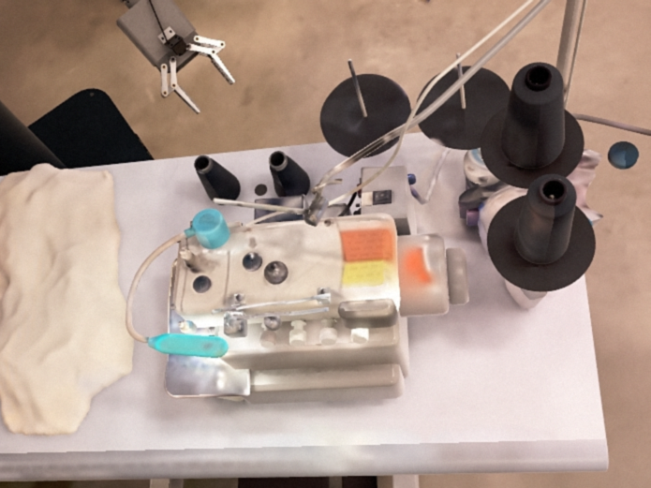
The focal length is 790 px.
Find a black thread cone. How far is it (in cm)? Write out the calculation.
Pixel: (534, 224)
Opposite edges: (520, 210), (571, 227)
Size in the image = √((571 − 520)² + (227 − 210)²) = 54 px
True size ≈ 5.6 cm
Distance = focal length × true size / size in the image = 790 × 5.6 / 54 = 81.9 cm
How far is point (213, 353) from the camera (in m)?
0.99
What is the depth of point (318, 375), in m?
1.09
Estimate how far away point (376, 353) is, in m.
1.03
